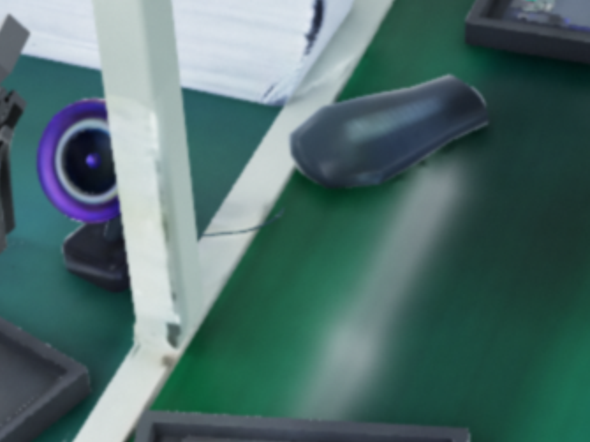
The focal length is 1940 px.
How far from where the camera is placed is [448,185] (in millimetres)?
2016

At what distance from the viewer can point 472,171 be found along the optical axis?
2.032 m

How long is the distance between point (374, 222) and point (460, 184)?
108mm

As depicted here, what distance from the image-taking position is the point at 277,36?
2.121 m

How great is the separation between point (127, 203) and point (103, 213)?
12.7 cm

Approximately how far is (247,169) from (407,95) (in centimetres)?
19.3

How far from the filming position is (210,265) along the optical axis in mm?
1925

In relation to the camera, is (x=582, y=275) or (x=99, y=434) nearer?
(x=99, y=434)

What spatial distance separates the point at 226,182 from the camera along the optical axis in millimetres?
2034

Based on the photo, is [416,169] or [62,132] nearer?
[62,132]

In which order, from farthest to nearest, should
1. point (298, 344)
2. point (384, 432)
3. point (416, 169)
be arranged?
point (416, 169) > point (298, 344) > point (384, 432)

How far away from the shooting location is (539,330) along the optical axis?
184.2 cm

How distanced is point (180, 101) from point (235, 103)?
0.447 meters

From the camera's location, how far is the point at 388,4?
226.8 cm

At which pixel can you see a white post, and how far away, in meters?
[136,9], 1.582 meters

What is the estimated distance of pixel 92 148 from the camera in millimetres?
1858

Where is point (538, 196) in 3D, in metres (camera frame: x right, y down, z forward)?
(0.249, -0.025, 1.995)

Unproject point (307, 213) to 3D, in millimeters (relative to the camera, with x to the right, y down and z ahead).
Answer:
(13, -7, 1992)
